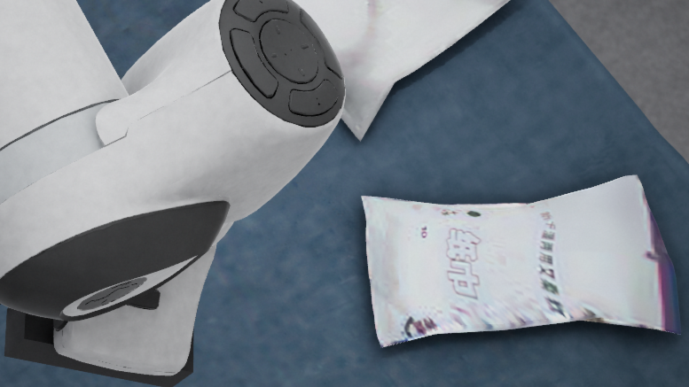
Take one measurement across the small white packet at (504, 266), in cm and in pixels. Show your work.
Physical span ≈ 21.7 cm
Opposite edges: (369, 276), (667, 254)
Apparent span = √((667 − 369)² + (276 − 254)²) = 299 px
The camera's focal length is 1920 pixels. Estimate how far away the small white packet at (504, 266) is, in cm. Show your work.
Distance from the camera = focal length × physical span ÷ apparent span = 1920 × 21.7 ÷ 299 = 139.3 cm
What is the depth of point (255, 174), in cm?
83.0
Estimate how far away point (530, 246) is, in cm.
134.9
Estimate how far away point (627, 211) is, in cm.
138.1
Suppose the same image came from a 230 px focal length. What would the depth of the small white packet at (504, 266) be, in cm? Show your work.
Distance from the camera = focal length × physical span ÷ apparent span = 230 × 21.7 ÷ 299 = 16.7 cm
